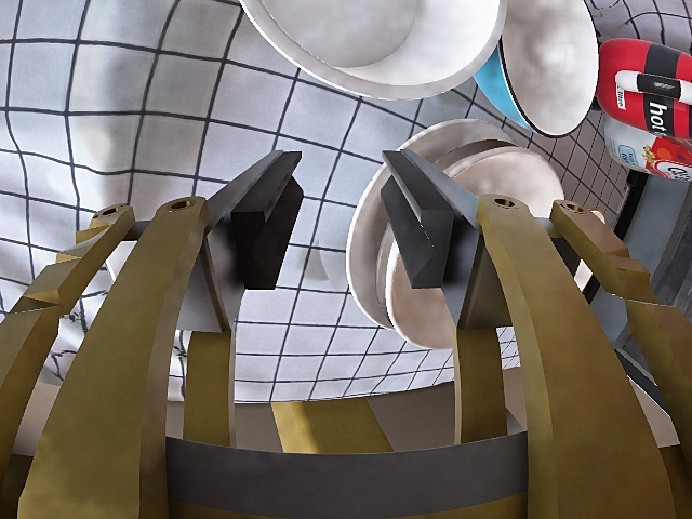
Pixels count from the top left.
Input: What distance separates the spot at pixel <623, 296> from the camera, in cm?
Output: approx. 3.0 cm
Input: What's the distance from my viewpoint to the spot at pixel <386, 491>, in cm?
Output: approx. 1.7 cm
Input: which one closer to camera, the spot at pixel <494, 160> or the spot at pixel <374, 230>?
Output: the spot at pixel <494, 160>
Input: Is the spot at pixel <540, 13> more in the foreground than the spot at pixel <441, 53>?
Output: no
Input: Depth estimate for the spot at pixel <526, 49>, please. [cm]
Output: approx. 20.5 cm
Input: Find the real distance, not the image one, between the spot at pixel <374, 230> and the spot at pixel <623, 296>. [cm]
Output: approx. 21.8 cm
